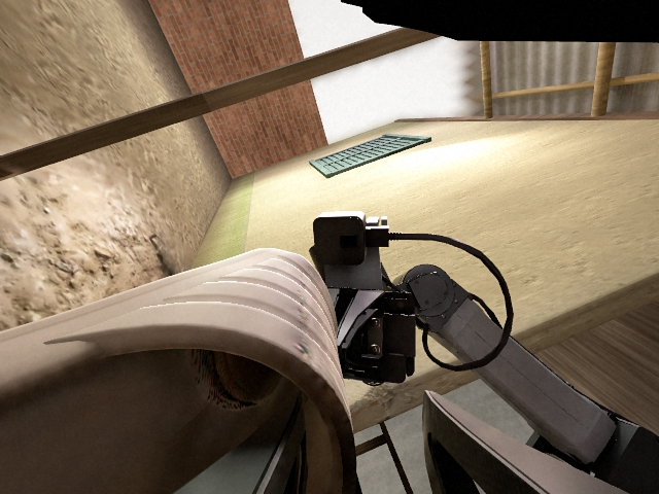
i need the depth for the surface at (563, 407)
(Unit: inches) Its depth is about 10.4 inches.
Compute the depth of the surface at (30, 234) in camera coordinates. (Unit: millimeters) Somewhere near 729 millimeters.
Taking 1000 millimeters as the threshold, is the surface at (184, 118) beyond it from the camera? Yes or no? No
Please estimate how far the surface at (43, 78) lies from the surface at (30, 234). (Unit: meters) The distance is about 0.706 meters.
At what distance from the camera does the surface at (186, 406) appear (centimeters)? 10.3 centimeters, roughly.
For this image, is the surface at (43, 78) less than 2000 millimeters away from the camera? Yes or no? Yes
